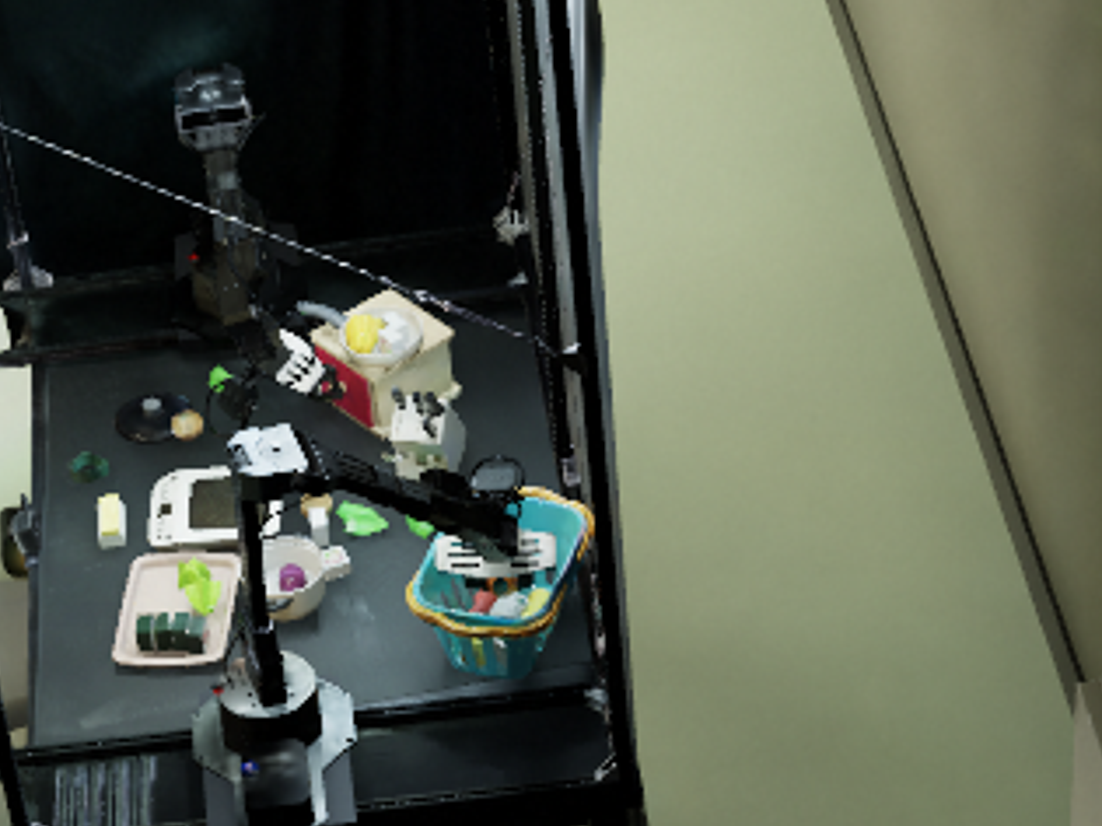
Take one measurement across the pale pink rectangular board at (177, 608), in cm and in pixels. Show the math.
Physical size ~ 15.0 cm
Edges: (122, 602), (230, 615)
Apparent size = sqrt((230 - 122)**2 + (615 - 602)**2) = 109 px
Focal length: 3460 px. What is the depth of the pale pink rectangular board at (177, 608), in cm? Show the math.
Distance from the camera = focal length * physical size / apparent size = 3460 * 15.0 / 109 = 476.1 cm
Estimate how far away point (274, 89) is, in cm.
511.3
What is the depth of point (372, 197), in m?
5.17
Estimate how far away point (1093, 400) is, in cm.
492.8
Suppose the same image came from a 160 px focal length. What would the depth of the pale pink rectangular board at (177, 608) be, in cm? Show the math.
Distance from the camera = focal length * physical size / apparent size = 160 * 15.0 / 109 = 22.0 cm
